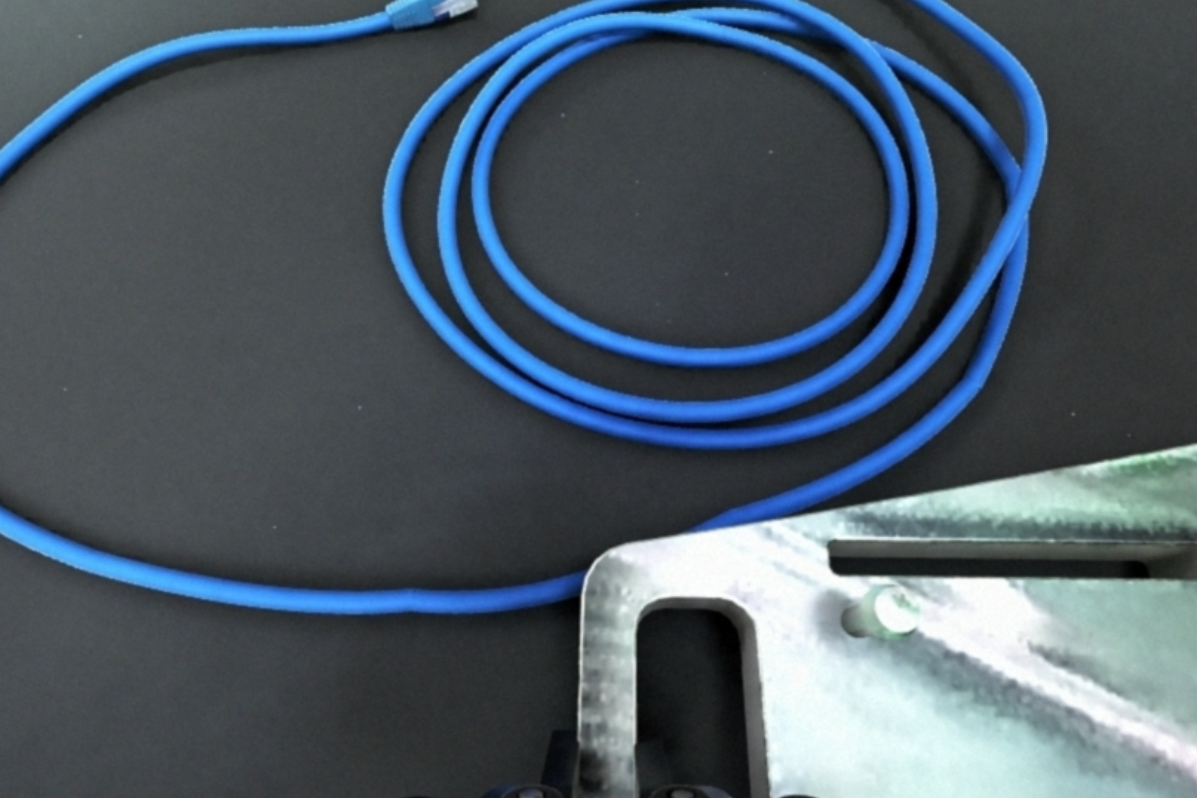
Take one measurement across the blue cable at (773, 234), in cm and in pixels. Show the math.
True size ≈ 22.7 cm
Edge pixels: (517, 31), (974, 394)
Size in pixels = √((974 − 517)² + (394 − 31)²) = 584 px
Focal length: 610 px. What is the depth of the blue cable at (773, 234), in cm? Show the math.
Distance = focal length × true size / size in pixels = 610 × 22.7 / 584 = 23.7 cm
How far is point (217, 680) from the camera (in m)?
0.170
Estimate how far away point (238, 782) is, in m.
0.161
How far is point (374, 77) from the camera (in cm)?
26.6
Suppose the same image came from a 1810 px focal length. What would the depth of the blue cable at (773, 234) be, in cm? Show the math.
Distance = focal length × true size / size in pixels = 1810 × 22.7 / 584 = 70.4 cm
